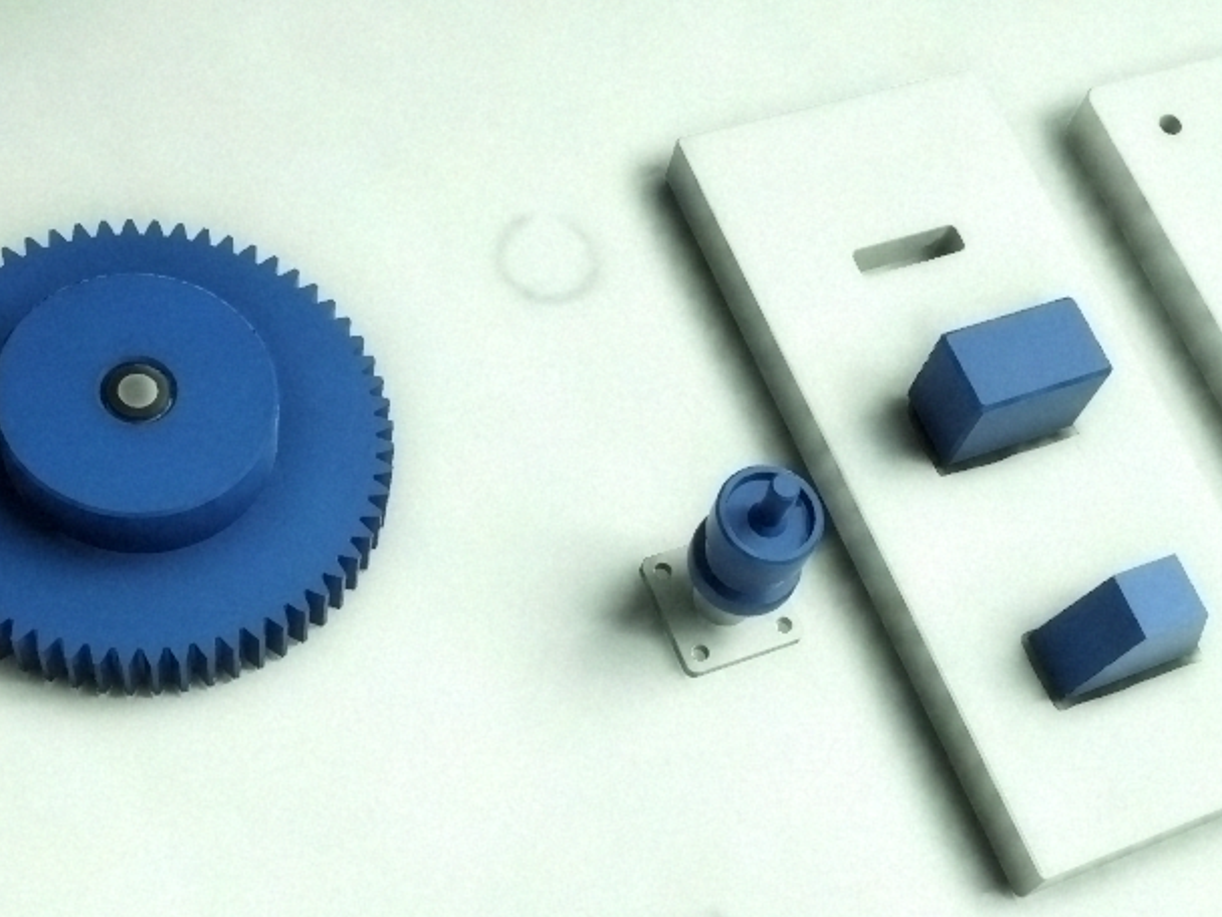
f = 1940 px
Question: How wide should I open the fingers to get around the blue stepped cylinder at 752,509, in mm? Number only.
Answer: 13

Question: How far should the jaws open to grab the blue block at 1128,618, in mm? Number only.
Answer: 22

Question: Estimate the camera's range to the blue stepped cylinder at 752,509. Measure in mm. Number only.
Answer: 235

